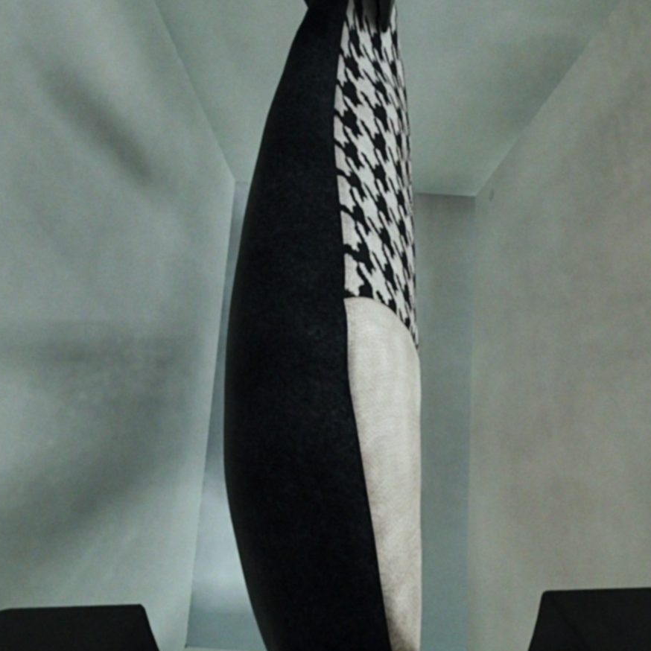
### need distance point (413,576) to the patchwork cushion at (323,605)
41 mm

### need distance point (366,389) to point (622,151)
334 mm

### need distance point (424,208) to point (39,256)
570 mm

### need distance point (348,216) to point (172,592)
556 mm

